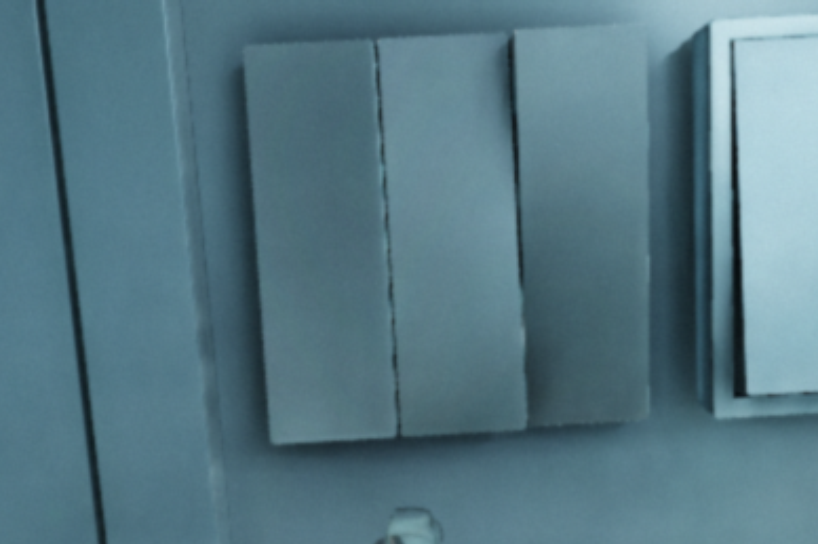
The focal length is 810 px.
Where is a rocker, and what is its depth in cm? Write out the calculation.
Pixel: (464, 161)
Edge pixels: (442, 35), (464, 432)
Size in the image = √((464 − 442)² + (432 − 35)²) = 398 px
Real size ≈ 8.5 cm
Distance from the camera = focal length × real size / size in the image = 810 × 8.5 / 398 = 17.3 cm
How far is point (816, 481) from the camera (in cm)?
19.4
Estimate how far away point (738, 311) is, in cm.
17.5
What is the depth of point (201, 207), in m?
0.183
